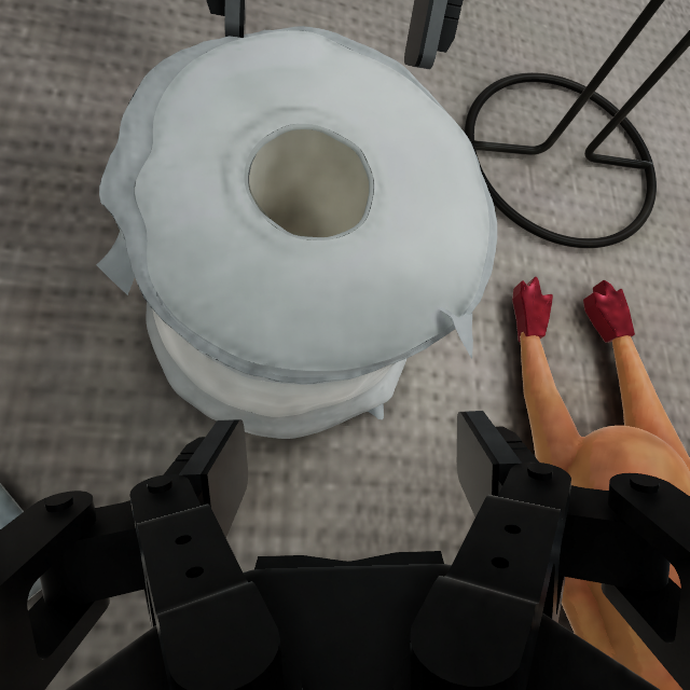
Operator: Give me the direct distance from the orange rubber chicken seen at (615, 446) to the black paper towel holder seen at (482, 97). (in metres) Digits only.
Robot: 0.224
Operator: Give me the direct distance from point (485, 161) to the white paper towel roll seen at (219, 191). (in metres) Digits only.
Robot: 0.209
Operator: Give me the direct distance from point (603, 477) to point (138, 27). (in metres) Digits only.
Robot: 0.335
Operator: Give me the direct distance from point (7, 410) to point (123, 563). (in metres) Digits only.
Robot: 0.149
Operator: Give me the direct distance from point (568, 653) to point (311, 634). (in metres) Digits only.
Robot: 0.033
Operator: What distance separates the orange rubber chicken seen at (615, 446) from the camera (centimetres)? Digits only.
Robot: 21.4
